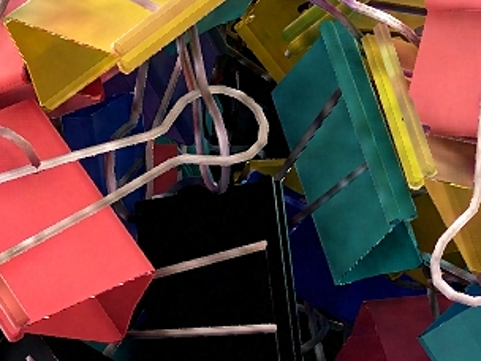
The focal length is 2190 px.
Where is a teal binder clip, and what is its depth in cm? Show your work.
Position in the image: (345, 102)
Edges: (296, 63), (372, 276)
Size in the image = √((372 − 296)² + (276 − 63)²) = 226 px
Physical size ≈ 4.4 cm
Depth = focal length × physical size ÷ size in the image = 2190 × 4.4 ÷ 226 = 42.6 cm
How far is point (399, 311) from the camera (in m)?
0.436
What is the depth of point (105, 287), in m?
0.360
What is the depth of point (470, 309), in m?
0.399
